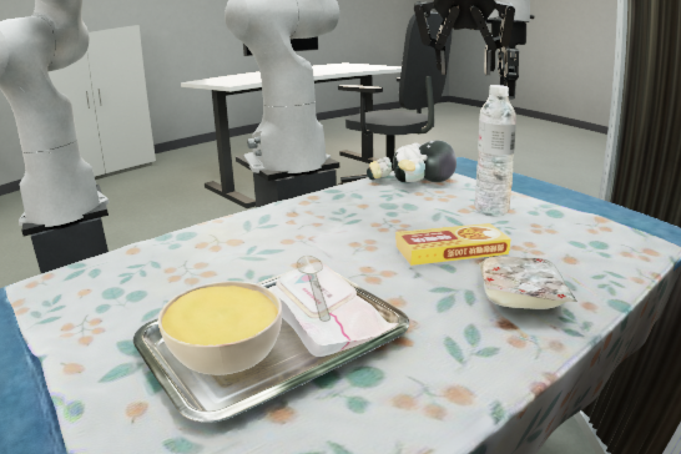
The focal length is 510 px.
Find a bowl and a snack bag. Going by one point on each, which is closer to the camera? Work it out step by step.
Bowl: pixel (243, 333), depth ≈ 45.5 cm
Snack bag: pixel (521, 284), depth ≈ 53.0 cm
Depths: 45.5 < 53.0
Closer to the camera: bowl
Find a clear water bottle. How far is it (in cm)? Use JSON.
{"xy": [493, 146], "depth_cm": 74.3}
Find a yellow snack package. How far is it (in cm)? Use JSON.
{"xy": [490, 238], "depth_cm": 66.5}
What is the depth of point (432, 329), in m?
0.524
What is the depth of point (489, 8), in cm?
57.1
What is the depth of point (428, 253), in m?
0.653
